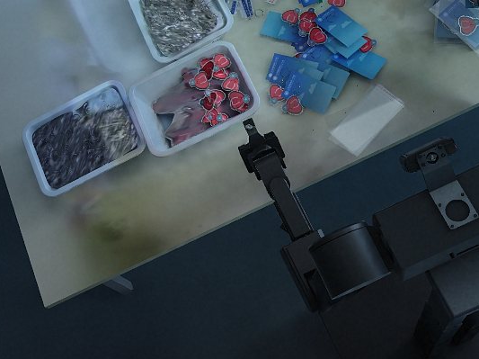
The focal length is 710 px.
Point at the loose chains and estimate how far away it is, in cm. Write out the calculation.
Position in the image: (60, 155)
Endpoints: (39, 162), (128, 114)
Apparent size = √((128 - 39)² + (162 - 114)²) = 101 px
Physical size ≈ 28.9 cm
Distance from the camera = focal length · physical size / apparent size = 710 · 28.9 / 101 = 203.2 cm
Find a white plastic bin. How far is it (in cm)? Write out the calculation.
Position in the image: (146, 121)
Endpoints: (139, 125), (247, 71)
Apparent size = √((247 - 139)² + (125 - 71)²) = 121 px
Physical size ≈ 32.9 cm
Distance from the camera = focal length · physical size / apparent size = 710 · 32.9 / 121 = 193.0 cm
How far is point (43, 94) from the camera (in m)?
2.181
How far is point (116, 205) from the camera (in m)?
2.003
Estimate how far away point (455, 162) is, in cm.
255.3
